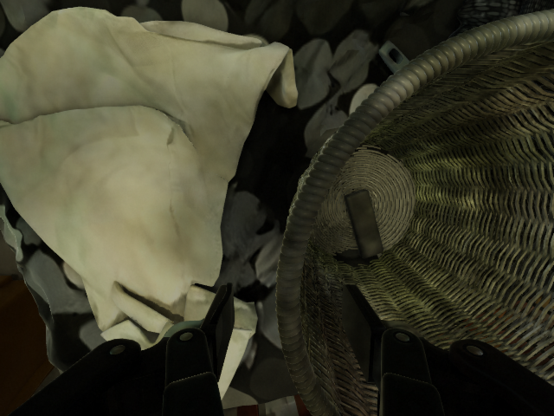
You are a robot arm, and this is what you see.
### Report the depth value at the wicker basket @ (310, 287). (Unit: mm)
around 263 millimeters

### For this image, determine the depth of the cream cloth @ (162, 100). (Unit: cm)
around 30 centimeters

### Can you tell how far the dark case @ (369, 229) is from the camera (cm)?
around 38 centimeters

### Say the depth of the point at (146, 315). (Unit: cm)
around 34 centimeters

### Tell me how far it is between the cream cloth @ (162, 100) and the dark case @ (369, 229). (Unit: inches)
around 13 inches

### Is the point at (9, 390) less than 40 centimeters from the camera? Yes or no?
no

